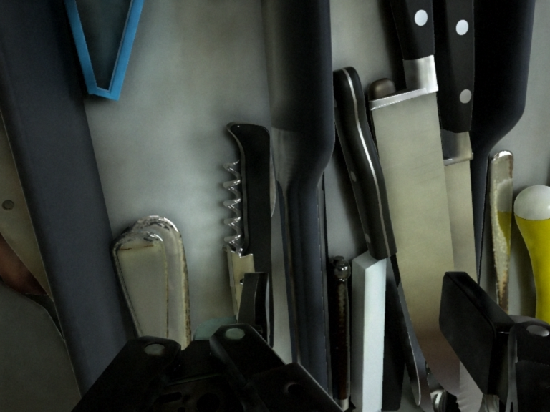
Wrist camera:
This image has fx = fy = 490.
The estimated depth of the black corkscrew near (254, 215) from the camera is 238 mm.
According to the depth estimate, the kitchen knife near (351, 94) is 227 mm from the camera.
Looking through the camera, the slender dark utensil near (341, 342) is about 280 mm away.
